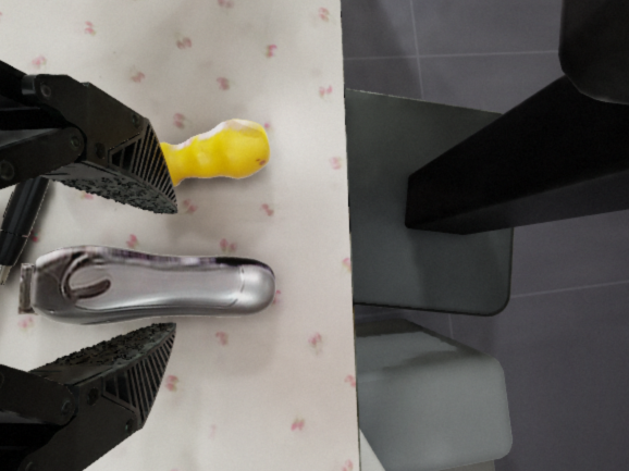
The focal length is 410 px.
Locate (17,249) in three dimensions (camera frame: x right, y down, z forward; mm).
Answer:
(-164, 8, 230)

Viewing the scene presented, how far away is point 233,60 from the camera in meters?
0.258

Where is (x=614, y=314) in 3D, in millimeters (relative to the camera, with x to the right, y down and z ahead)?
(1117, 295, 1511)

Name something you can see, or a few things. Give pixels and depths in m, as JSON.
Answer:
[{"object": "grey hair clipper", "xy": [152, 280], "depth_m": 0.215}, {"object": "yellow screwdriver", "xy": [206, 160], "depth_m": 0.227}]

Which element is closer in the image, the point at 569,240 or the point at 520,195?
the point at 520,195

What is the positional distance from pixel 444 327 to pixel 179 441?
1.317 m

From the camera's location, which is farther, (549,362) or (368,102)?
(549,362)

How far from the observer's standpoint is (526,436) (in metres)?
1.441

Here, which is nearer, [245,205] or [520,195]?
[245,205]

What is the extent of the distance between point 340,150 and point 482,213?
0.570 m

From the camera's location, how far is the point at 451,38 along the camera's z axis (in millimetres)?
1493

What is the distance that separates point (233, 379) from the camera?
0.806ft

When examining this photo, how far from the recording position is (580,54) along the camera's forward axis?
0.774 feet

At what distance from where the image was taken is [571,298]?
1493 mm

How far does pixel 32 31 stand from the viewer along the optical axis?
0.809ft

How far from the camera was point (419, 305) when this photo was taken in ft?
3.535

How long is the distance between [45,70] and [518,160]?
57.2 centimetres

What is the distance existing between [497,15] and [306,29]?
1.597 m
